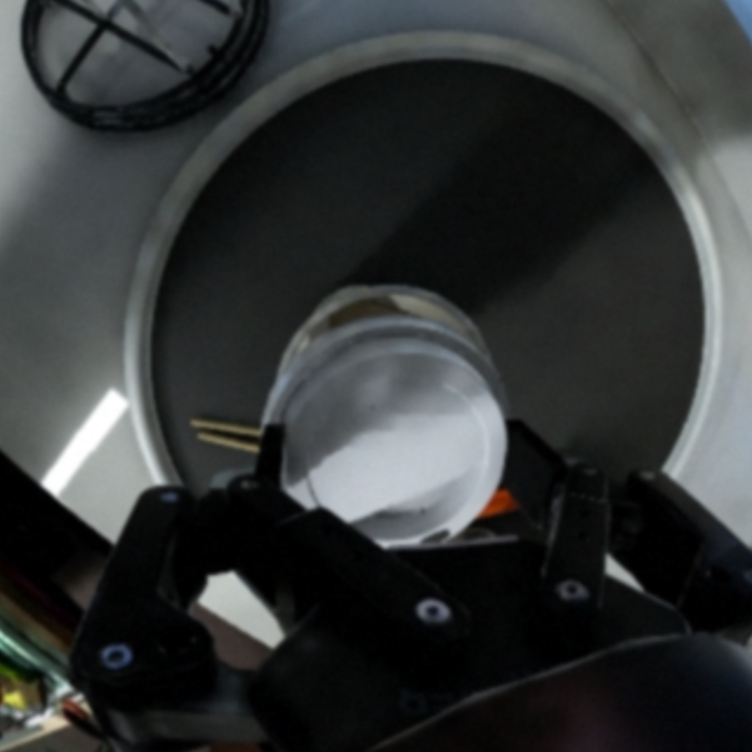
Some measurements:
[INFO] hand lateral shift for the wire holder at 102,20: Left by 14.5 cm.
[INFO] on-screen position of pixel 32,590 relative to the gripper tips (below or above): Below.
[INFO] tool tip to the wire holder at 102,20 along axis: 11.7 cm.
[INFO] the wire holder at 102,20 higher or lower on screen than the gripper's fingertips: Higher.
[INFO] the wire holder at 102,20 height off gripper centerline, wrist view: Up by 20.6 cm.
